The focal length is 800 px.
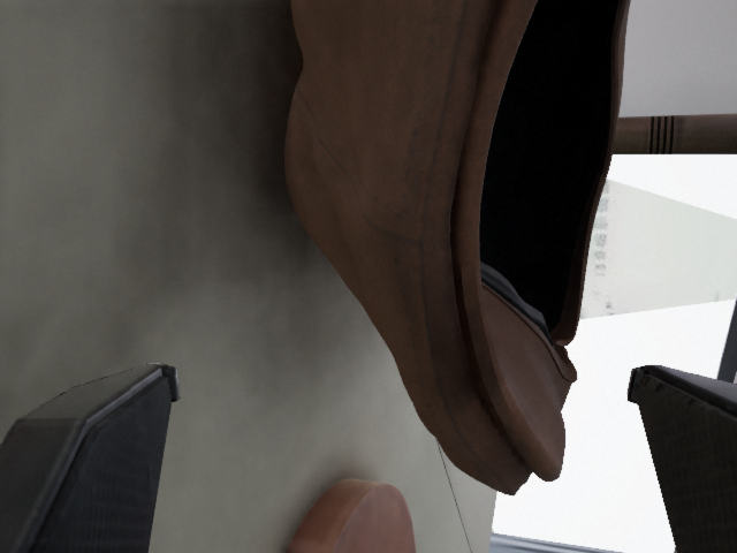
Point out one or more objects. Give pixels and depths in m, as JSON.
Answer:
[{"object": "brown cap", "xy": [404, 164], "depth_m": 0.099}]

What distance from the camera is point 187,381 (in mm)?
168

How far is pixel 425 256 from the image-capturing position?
10.3 centimetres

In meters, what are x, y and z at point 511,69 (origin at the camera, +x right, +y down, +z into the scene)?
(0.059, -0.086, 0.331)

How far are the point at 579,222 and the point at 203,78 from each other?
6.61 inches

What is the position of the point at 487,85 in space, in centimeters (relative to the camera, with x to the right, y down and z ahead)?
(1.4, -2.3, 9.6)

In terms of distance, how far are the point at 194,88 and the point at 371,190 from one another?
75 millimetres

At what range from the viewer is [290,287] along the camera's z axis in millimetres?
217

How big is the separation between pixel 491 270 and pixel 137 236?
102mm

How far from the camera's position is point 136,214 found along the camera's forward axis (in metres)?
0.148

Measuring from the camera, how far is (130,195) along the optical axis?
14.6 centimetres

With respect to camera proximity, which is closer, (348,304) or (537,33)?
(348,304)

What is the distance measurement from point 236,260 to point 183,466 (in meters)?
0.048

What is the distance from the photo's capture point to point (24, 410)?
0.402 ft

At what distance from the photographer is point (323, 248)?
0.195m

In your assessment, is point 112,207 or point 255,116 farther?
point 255,116

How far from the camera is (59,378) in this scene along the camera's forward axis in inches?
5.11

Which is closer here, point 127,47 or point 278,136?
point 127,47
